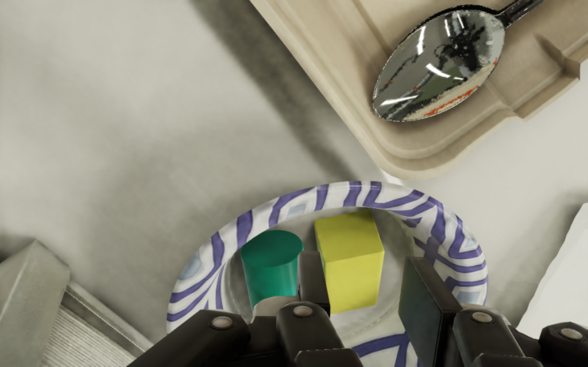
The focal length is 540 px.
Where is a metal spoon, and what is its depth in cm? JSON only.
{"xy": [401, 90], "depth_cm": 22.6}
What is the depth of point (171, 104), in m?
0.232
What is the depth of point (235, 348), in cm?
11.2
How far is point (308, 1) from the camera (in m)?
0.207
